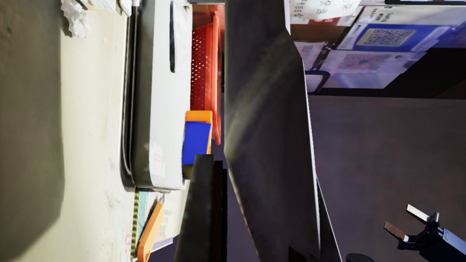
Is the crumpled white paper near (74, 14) less than 50 centimetres from the gripper's fingertips? Return a boolean. Answer: true
